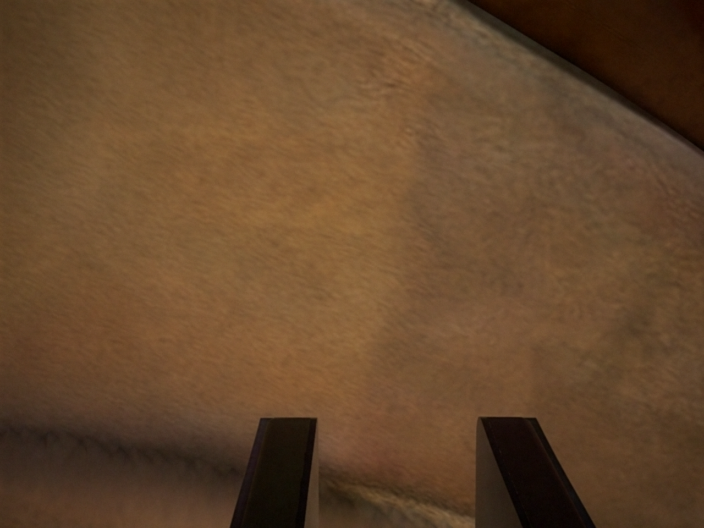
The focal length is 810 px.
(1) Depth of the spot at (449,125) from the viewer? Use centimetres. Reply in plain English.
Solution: Looking through the camera, the spot at (449,125) is about 19.7 centimetres away.
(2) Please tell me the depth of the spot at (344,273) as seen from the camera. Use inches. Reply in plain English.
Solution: In this image, the depth of the spot at (344,273) is roughly 8.6 inches.
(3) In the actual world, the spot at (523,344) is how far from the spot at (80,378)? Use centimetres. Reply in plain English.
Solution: Between the spot at (523,344) and the spot at (80,378), the distance is 13.1 centimetres.
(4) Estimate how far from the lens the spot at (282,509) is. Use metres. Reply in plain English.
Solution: The spot at (282,509) is at a depth of 0.082 metres.
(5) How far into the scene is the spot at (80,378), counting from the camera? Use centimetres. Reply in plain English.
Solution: The camera is separated from the spot at (80,378) by 24.2 centimetres.
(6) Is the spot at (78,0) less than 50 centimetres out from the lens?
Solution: yep
